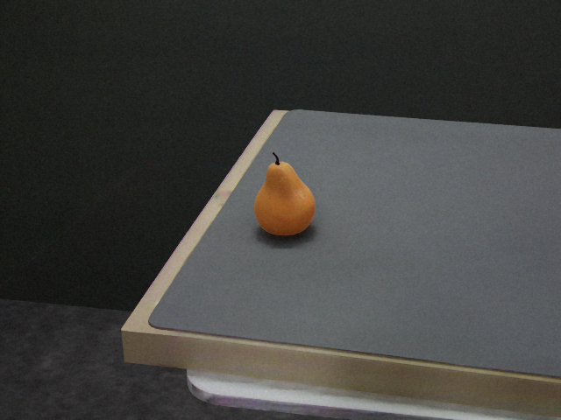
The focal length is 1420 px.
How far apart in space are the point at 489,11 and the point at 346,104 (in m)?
0.334

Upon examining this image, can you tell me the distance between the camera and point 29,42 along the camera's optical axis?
9.302ft

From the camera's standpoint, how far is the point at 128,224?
2.969 metres

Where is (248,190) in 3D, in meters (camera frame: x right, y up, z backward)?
(-0.041, 0.025, -1.804)

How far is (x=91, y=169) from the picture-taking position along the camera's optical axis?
9.618ft

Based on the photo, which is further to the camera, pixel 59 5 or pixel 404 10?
pixel 59 5

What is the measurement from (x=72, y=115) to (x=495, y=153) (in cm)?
124.3

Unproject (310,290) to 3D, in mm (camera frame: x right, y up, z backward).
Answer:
(33, -90, -1567)

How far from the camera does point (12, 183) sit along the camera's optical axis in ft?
9.834

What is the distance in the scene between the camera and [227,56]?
8.981ft

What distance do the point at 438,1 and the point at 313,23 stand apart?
24.2 centimetres

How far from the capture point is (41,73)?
2860 millimetres

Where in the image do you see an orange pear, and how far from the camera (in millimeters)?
[280,207], 1649 millimeters

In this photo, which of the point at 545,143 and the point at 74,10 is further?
the point at 74,10

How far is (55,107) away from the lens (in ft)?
9.471

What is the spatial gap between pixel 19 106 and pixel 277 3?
23.98 inches

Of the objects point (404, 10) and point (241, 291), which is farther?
point (404, 10)

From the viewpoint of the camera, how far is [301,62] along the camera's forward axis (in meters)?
2.703
